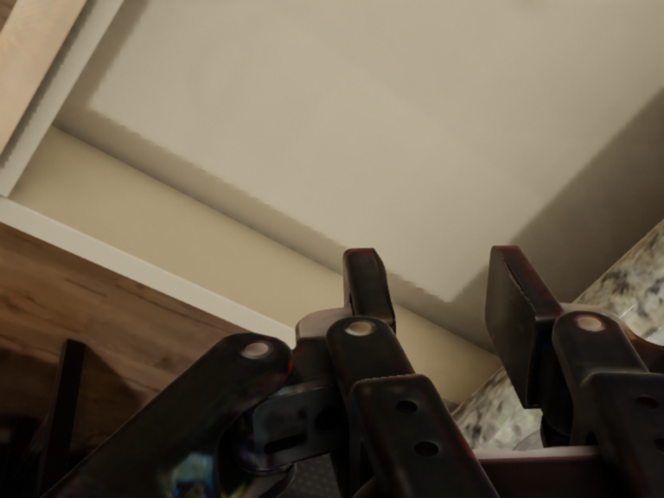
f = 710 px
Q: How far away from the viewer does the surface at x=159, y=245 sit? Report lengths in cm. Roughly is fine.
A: around 33 cm
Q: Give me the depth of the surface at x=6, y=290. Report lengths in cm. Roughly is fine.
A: around 126 cm
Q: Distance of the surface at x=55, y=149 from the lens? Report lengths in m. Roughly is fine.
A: around 0.34 m
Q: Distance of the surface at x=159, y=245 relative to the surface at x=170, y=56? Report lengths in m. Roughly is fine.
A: around 0.09 m
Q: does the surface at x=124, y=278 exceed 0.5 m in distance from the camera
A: yes
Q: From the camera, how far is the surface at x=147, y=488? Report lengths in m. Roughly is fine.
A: around 0.09 m
